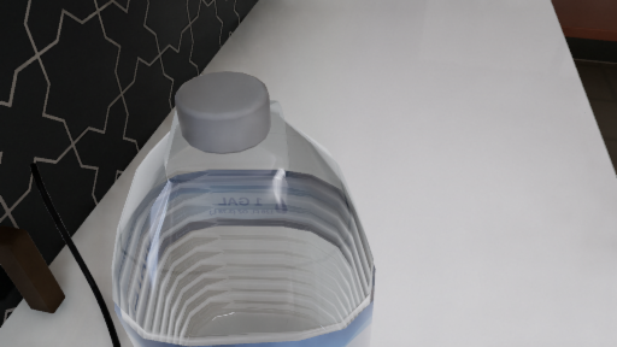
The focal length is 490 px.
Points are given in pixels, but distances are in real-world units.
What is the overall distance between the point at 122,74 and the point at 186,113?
0.44 meters

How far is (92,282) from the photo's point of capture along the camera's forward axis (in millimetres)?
468

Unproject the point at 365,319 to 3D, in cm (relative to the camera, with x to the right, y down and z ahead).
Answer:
(3.2, 8.3, 27.5)

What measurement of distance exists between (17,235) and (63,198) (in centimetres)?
11.5

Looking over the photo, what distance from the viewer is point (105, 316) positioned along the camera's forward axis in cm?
45.1

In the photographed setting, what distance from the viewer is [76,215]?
1.850ft

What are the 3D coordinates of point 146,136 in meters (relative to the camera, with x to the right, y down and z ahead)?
(-0.232, -0.053, 0.694)

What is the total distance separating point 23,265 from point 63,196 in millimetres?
117

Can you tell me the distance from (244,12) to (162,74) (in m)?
0.36

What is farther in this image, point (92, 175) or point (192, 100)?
point (92, 175)

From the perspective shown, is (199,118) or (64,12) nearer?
(199,118)

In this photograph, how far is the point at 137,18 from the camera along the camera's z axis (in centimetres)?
62.7

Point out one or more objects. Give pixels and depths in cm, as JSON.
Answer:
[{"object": "brown block", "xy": [15, 260], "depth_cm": 43.0}]

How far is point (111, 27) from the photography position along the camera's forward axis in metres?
0.57

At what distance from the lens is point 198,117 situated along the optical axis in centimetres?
22.2

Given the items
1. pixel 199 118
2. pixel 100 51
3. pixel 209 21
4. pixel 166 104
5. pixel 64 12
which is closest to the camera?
pixel 199 118

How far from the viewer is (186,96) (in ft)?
0.76

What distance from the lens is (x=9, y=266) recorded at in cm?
44.0
